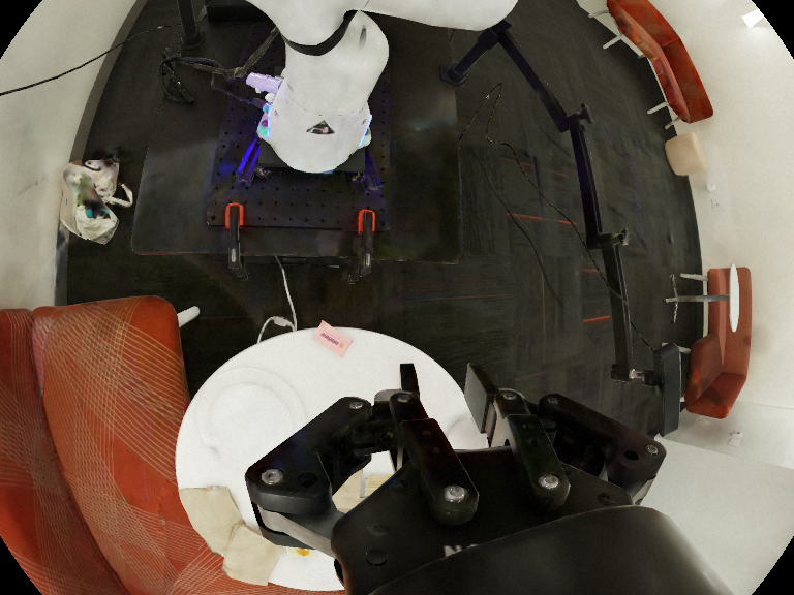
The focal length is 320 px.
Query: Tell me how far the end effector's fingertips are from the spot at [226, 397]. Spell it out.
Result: Forty-two centimetres
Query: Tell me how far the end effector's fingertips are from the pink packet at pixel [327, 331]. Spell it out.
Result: Thirty-seven centimetres
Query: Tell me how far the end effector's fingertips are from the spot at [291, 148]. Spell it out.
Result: Thirty-nine centimetres
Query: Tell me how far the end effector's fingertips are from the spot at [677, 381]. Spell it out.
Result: Forty centimetres
